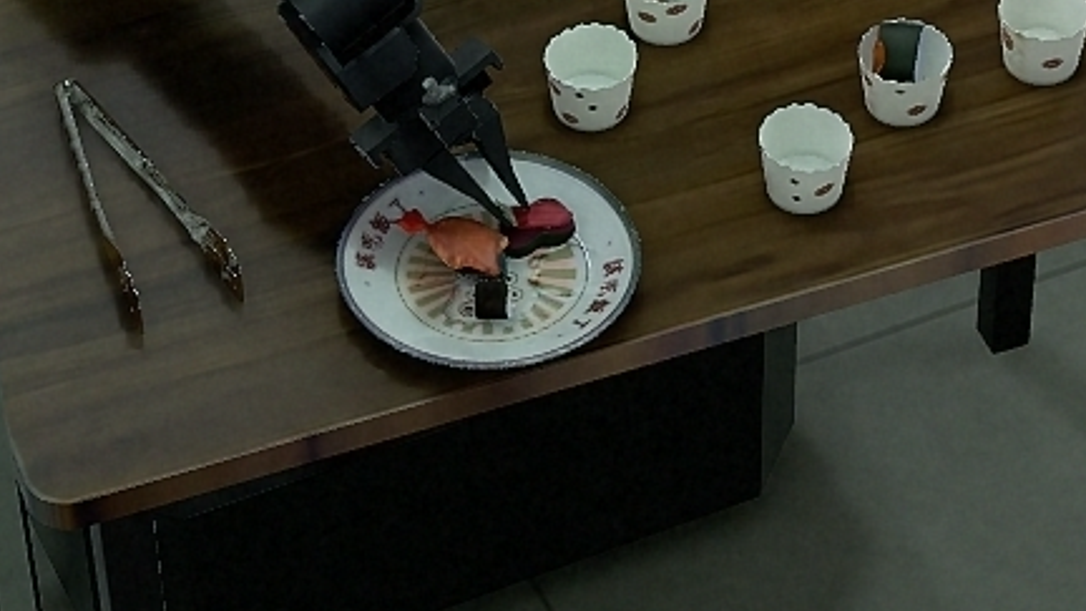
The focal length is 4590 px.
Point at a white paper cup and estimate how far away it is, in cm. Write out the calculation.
Pixel: (1049, 41)
Edge pixels: (1000, 31), (1085, 31)
Size in pixels = 1085 - 1000 = 85 px
Real size ≈ 5.5 cm
Depth = focal length × real size / size in pixels = 4590 × 5.5 / 85 = 297.0 cm
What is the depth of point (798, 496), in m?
3.76
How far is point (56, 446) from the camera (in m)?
2.81
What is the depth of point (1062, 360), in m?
3.85
